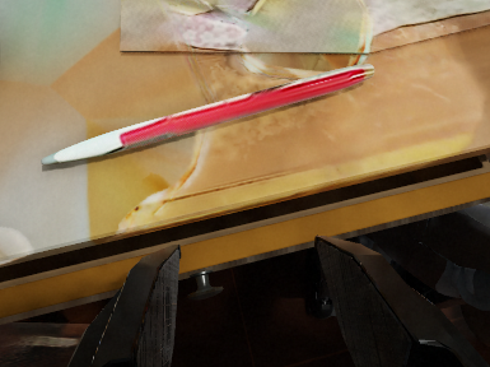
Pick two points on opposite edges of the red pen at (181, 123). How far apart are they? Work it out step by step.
Physical span ≈ 16.3 cm
Edges: (40, 163), (374, 69)
Span in the image = √((374 - 40)² + (163 - 69)²) = 347 px
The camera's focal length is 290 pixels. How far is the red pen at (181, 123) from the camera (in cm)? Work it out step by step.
Distance = focal length × physical span / span in the image = 290 × 16.3 / 347 = 13.6 cm
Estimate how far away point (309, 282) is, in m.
0.801
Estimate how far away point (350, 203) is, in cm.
16.7
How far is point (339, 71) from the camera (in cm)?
14.2
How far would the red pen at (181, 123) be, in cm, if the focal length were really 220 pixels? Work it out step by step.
Distance = focal length × physical span / span in the image = 220 × 16.3 / 347 = 10.3 cm
